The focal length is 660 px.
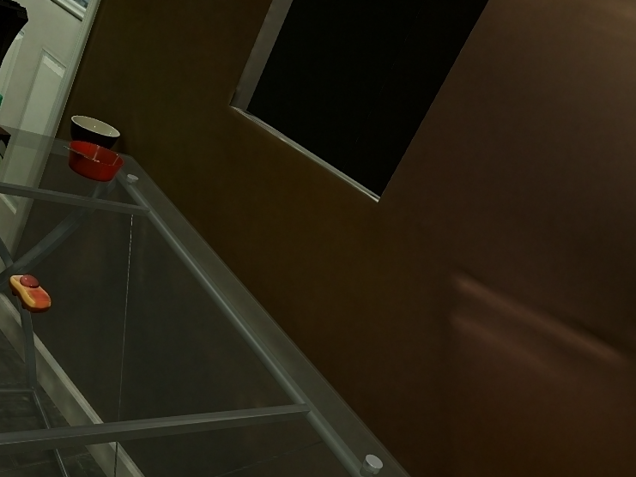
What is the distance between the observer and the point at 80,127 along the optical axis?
149.7 cm

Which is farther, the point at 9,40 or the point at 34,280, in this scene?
the point at 9,40

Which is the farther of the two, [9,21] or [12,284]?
[9,21]

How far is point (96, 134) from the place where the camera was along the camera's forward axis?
150.2 centimetres

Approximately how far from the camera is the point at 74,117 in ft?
5.068

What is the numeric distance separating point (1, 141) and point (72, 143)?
32.5cm

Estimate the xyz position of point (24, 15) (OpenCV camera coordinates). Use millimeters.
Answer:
(-482, -365, 1069)

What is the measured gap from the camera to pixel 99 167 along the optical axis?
1387mm

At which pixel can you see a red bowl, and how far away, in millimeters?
[109,167], 1398 millimeters

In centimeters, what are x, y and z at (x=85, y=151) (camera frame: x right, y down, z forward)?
(-52.4, -19.5, 146.7)

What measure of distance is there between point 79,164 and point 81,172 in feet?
0.063

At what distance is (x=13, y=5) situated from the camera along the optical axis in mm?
1065

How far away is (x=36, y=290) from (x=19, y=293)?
2.3cm

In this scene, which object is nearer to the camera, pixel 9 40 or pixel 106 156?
pixel 9 40

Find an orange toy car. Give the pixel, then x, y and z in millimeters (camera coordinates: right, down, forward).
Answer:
(21, 287), at (-397, 66, 874)

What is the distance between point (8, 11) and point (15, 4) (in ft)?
0.064

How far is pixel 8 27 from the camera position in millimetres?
1070

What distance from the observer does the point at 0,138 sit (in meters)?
1.098

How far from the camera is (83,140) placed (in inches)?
59.38
